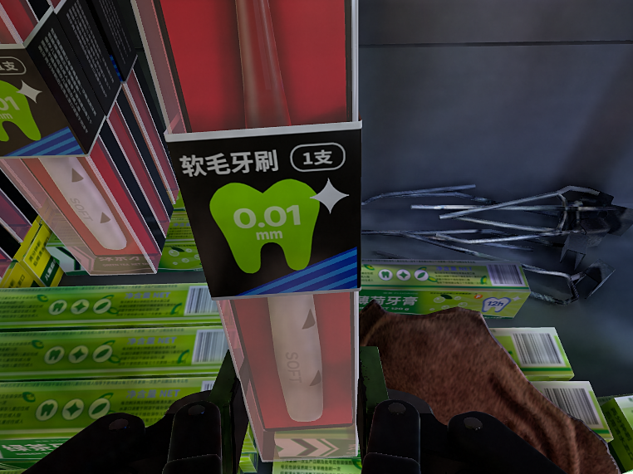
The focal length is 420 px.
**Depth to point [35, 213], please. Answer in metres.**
0.259

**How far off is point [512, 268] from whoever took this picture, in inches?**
14.2

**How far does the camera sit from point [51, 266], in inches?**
15.6

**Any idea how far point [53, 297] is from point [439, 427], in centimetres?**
28.1

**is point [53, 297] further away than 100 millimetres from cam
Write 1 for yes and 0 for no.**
1

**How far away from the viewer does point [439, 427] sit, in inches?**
4.4

